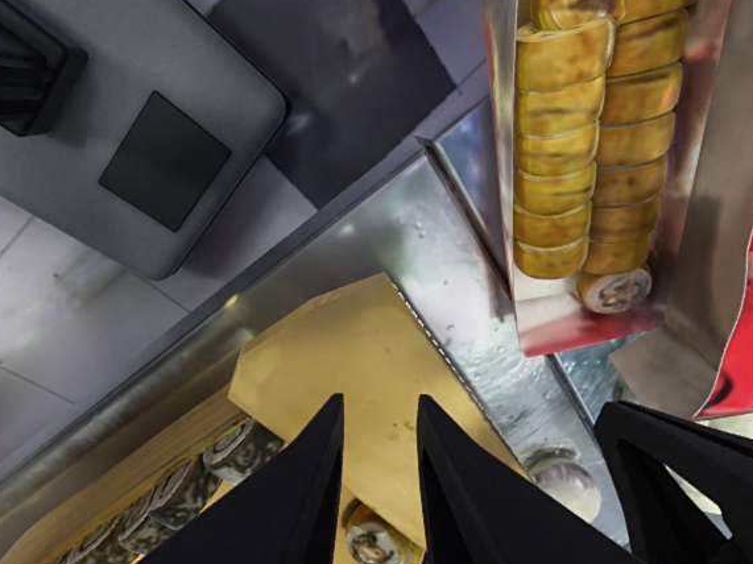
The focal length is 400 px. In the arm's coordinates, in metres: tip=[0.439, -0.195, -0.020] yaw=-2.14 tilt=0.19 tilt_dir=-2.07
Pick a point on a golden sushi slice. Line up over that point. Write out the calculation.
Golden sushi slice: pixel (540, 69)
Spot straight below the gripper: (350, 314)
Error right in the image ~ 0.100 m
Error up in the image ~ 0.095 m
Image right, in the arm's axes = (cos(yaw), sin(yaw)) = (cos(-2.14), sin(-2.14)) = (-0.539, -0.842)
Image up, in the arm's axes = (-sin(yaw), cos(yaw)) = (0.842, -0.539)
Move = error right * image right + error up * image up = 0.100 * (-0.539, -0.842) + 0.095 * (0.842, -0.539) = (0.026, -0.135) m
New position = tip + move = (0.439, -0.195) + (0.026, -0.135) = (0.465, -0.330) m
Length of the move = sqrt(0.026**2 + (-0.135)**2) = 0.137 m
Already lined up (within 0.02 m)? 0.137 >= 0.02, so no
